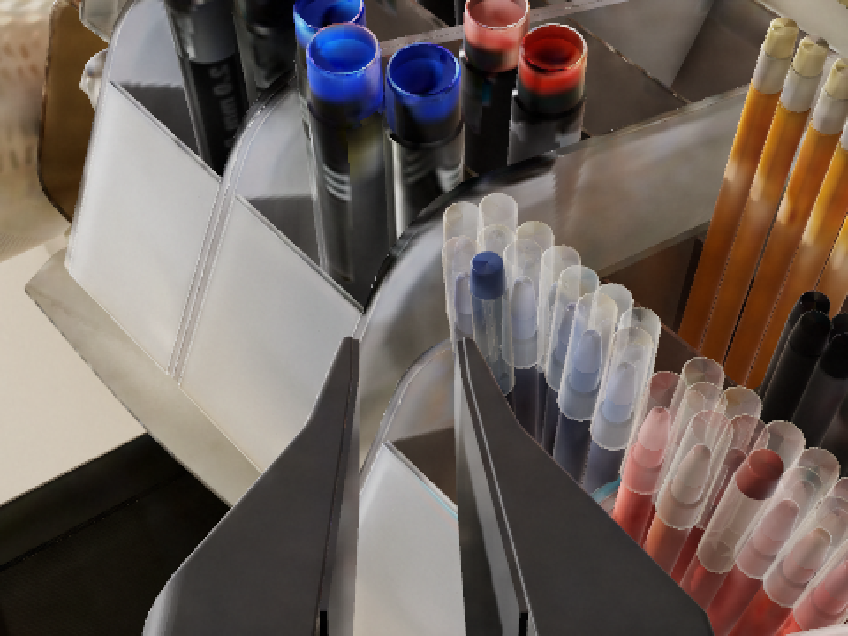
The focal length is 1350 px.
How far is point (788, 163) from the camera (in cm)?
31.0
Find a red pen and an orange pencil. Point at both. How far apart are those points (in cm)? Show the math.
Red pen: pixel (695, 499), depth ≈ 23.9 cm
Orange pencil: pixel (755, 211), depth ≈ 32.6 cm
Offset in the image plane ≈ 6.8 cm
Depth offset = 32.6 - 23.9 = 8.7 cm
Straight-line distance = √(offset in the image plane² + depth offset²) = √(6.8² + 8.7²) = 11.0 cm
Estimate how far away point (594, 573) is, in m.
0.164
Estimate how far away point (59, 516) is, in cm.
49.4
